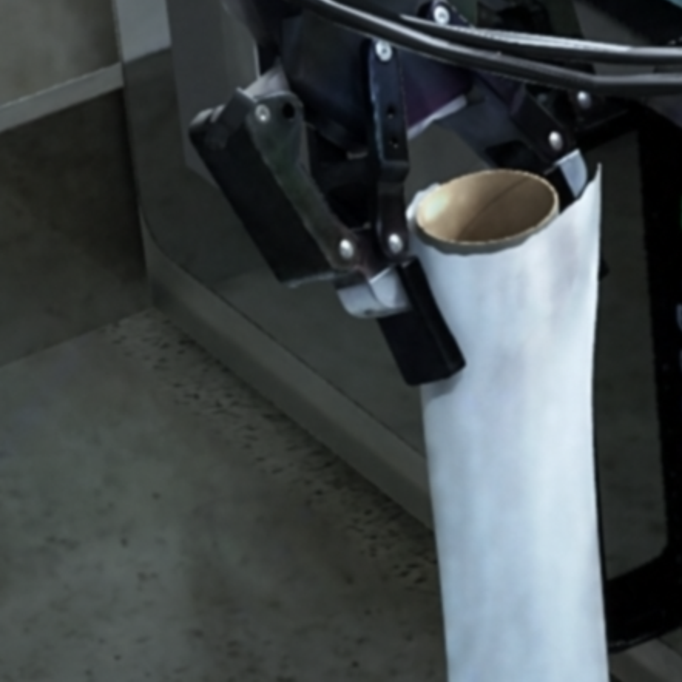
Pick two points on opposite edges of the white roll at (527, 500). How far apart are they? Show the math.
True size ≈ 5.2 cm
Edges: (432, 503), (595, 498)
Apparent size = √((595 - 432)² + (503 - 498)²) = 163 px
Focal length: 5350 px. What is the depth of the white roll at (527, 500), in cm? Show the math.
Depth = focal length · true size / apparent size = 5350 · 5.2 / 163 = 170.7 cm
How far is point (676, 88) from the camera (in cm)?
146.8
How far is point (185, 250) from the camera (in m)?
2.04
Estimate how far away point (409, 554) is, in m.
1.95
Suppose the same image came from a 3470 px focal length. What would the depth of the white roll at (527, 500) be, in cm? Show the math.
Depth = focal length · true size / apparent size = 3470 · 5.2 / 163 = 110.7 cm
